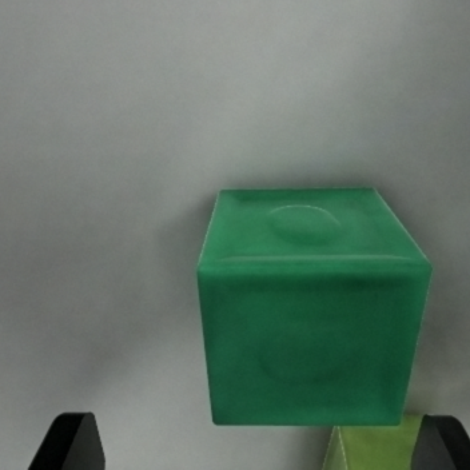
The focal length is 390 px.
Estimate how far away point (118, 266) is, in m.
0.15
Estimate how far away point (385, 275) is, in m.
0.09
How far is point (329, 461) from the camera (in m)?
0.20
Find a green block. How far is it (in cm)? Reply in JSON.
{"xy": [327, 286], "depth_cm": 9.1}
